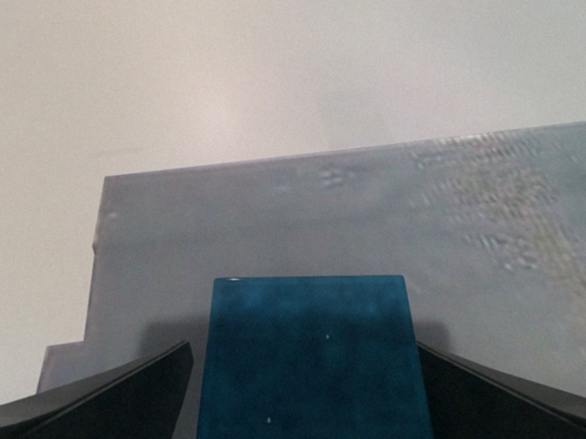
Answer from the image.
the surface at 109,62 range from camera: 26.2 centimetres
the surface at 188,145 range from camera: 21.7 centimetres
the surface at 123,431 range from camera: 7.6 centimetres
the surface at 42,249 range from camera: 18.0 centimetres
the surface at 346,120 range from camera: 22.5 centimetres
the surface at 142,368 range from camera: 8.4 centimetres
